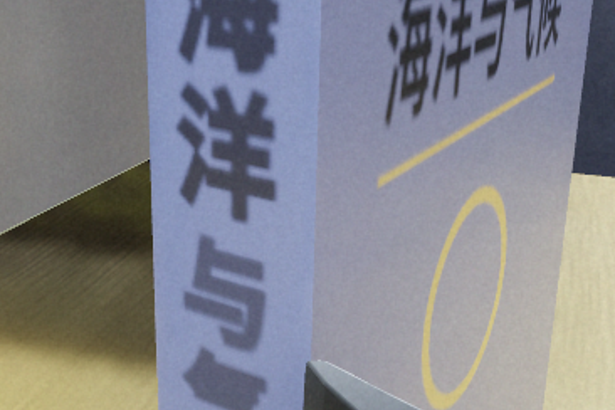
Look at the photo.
Relative to my fingertips, how far to the side is the spot at pixel (461, 301)?
A: right by 73 millimetres B: left by 73 millimetres
A
How far forward is the spot at pixel (478, 350), measured from the fingertips along where the gripper points?
A: 163 millimetres B: 103 millimetres
B
Do I correct left or right to get aligned with the spot at pixel (478, 350)?
A: right B: left
A
